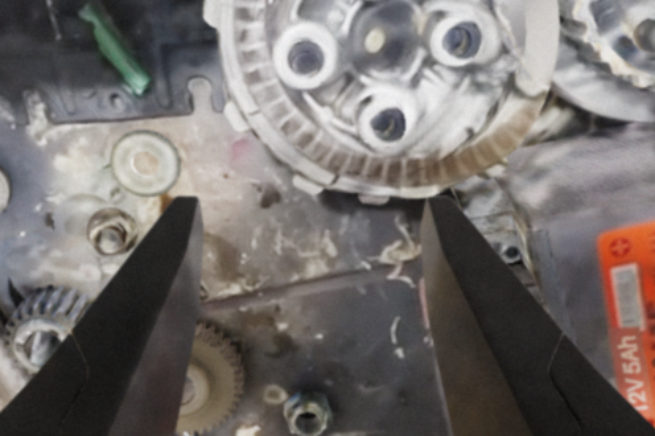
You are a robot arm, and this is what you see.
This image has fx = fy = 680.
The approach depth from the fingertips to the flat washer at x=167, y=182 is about 117 millimeters.
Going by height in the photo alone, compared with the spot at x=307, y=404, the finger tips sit higher.
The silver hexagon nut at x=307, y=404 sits 213 millimeters from the gripper's fingertips.
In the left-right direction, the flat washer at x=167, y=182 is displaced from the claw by 57 millimeters to the left.
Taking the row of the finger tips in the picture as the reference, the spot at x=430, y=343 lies below it.
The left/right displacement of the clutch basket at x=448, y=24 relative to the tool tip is 46 millimeters to the right.
